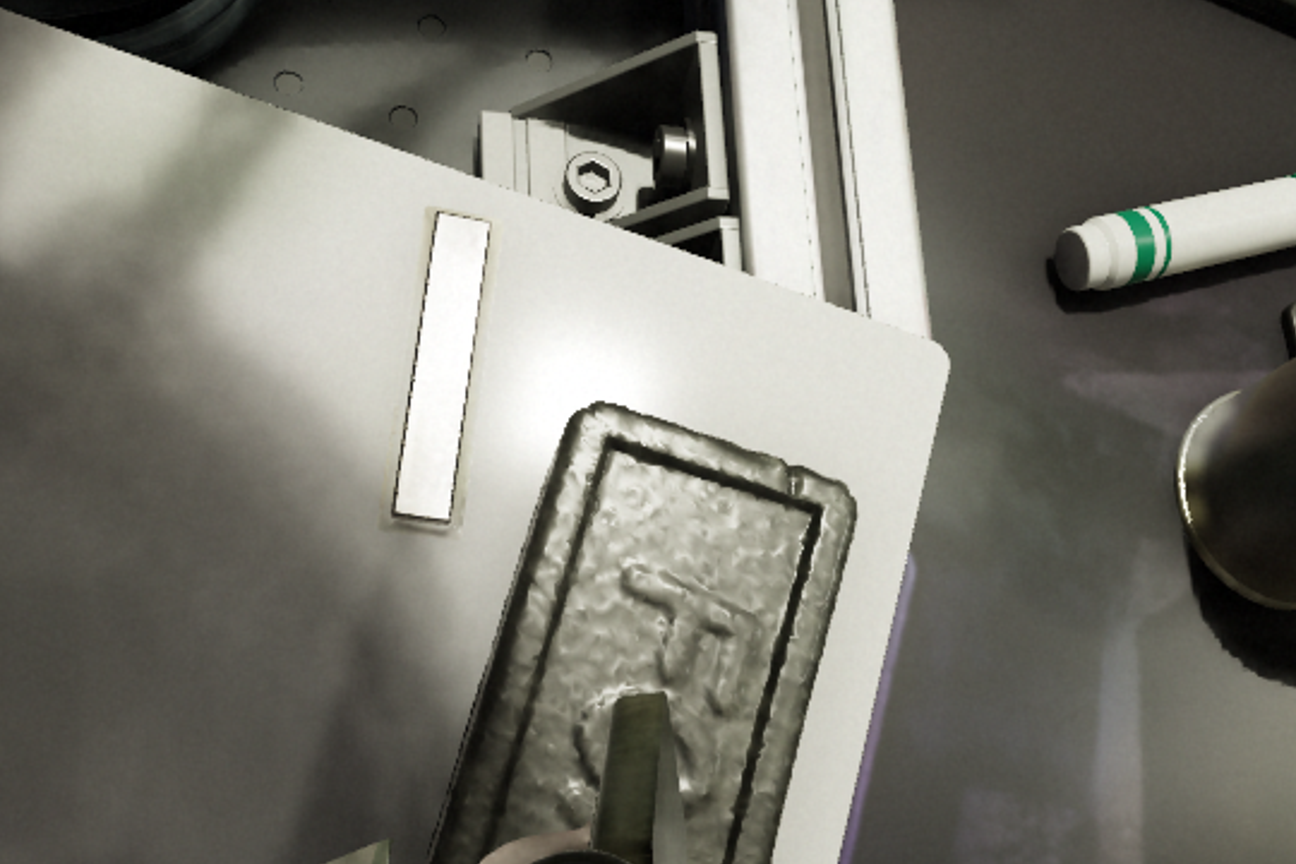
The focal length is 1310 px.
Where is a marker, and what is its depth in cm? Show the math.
Position in the image: (1182, 238)
Edge pixels: (1177, 199), (1193, 268)
Size in the image = √((1193 - 1177)² + (268 - 199)²) = 71 px
Actual size ≈ 1.8 cm
Distance from the camera = focal length × actual size / size in the image = 1310 × 1.8 / 71 = 33.2 cm
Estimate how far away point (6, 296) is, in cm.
21.9
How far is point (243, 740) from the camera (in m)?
0.213
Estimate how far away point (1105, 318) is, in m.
0.344
